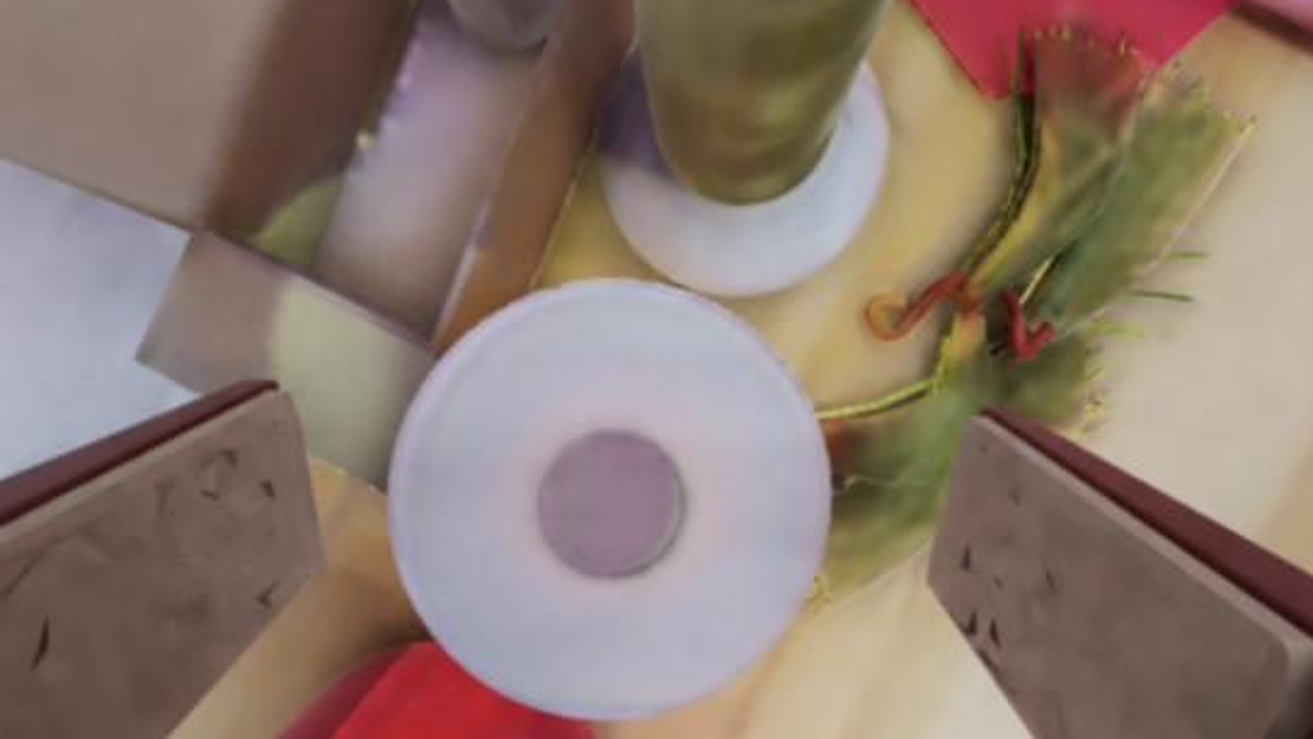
[request] Which is at less depth: the olive thread spool near (740,139) or the green tassel near (1105,204)?
[reply] The olive thread spool
[request] Does the white thread spool near (522,519) measure less than 0.08 metres from side to side? Reply YES or NO.
[reply] YES
[request] How far is the white thread spool near (522,519) from where the picture was taken (meters)?
[reply] Approx. 0.083 metres
